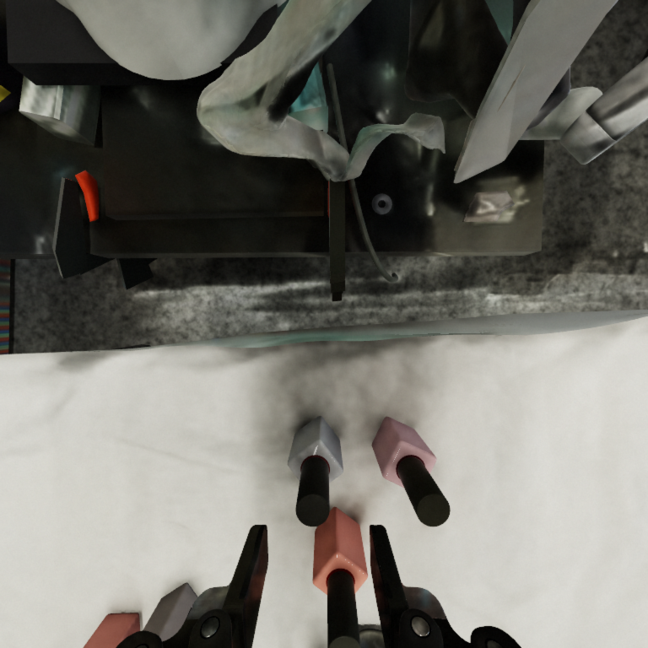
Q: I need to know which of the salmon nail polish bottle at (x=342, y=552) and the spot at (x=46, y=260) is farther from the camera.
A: spot at (x=46, y=260)
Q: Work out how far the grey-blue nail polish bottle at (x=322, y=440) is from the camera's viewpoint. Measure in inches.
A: 6.8
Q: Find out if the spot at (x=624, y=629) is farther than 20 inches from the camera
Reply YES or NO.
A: NO
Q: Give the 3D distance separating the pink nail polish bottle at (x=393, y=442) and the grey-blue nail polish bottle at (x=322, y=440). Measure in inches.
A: 1.8
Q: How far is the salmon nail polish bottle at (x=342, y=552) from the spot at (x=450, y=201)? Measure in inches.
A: 12.5
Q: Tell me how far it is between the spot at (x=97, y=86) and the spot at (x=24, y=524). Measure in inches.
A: 15.4
